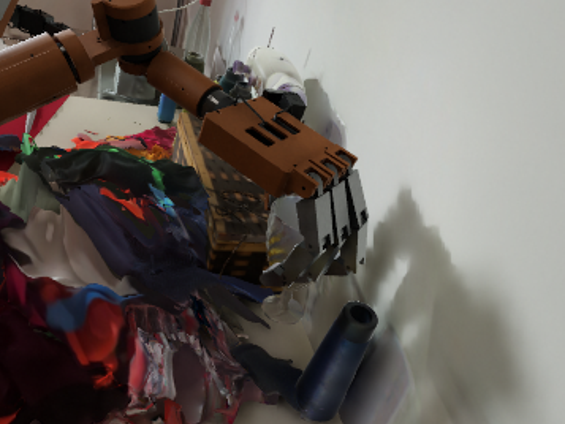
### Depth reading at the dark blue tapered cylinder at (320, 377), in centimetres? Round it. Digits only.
67

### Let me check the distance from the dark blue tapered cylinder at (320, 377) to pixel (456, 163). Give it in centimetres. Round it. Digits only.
33

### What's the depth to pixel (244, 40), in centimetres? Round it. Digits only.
136

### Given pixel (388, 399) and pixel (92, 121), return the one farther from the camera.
pixel (92, 121)

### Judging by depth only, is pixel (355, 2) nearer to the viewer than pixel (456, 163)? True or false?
false

